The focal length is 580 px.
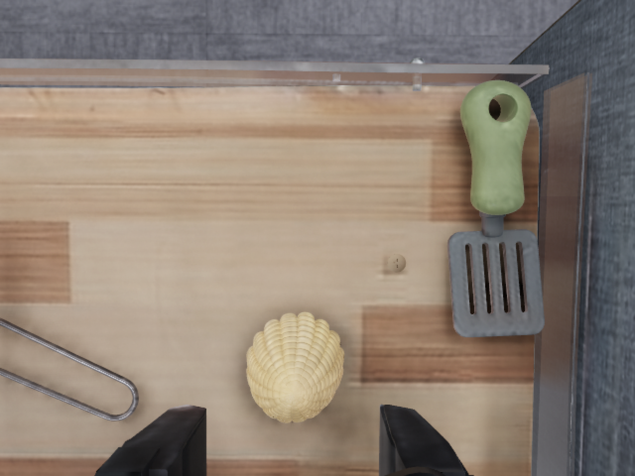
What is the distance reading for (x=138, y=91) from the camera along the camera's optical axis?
0.213 m

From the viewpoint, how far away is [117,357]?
0.722 feet

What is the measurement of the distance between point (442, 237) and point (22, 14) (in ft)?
2.609

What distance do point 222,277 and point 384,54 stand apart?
653 mm

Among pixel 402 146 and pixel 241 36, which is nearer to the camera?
pixel 402 146

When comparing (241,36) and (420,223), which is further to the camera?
(241,36)

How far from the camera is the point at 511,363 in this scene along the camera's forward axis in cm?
22.0

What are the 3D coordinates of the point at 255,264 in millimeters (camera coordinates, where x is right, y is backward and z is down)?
(-23, -217, 10)

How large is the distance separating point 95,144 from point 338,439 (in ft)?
0.473

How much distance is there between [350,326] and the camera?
219 millimetres

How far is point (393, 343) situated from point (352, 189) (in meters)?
0.060

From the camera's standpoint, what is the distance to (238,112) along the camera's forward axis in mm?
213

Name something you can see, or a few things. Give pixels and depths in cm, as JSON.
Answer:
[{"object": "yellow corn", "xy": [304, 362], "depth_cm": 18.6}, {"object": "silver metal pan", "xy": [54, 348], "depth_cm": 21.4}]

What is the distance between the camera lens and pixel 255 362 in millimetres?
198

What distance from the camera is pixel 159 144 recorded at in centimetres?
21.4

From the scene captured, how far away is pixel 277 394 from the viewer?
182 millimetres

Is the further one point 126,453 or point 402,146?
point 402,146

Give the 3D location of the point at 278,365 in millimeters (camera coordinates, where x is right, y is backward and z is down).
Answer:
(-13, -186, 41)
